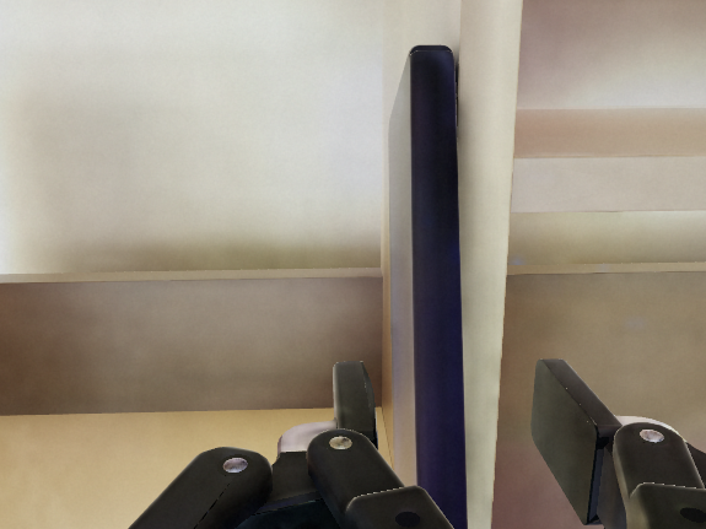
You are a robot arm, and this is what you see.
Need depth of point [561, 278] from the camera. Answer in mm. 456 mm.
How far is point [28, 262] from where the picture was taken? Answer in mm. 486 mm.
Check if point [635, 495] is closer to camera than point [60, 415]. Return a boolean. True
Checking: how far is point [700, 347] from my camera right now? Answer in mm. 473 mm.
